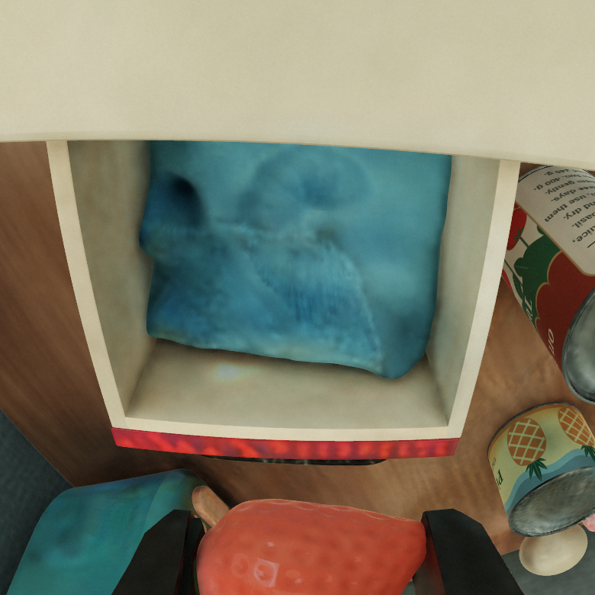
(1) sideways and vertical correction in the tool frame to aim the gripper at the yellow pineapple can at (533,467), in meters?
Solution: Right by 0.116m, down by 0.095m.
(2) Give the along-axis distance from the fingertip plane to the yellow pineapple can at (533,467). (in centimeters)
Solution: 9.7cm.
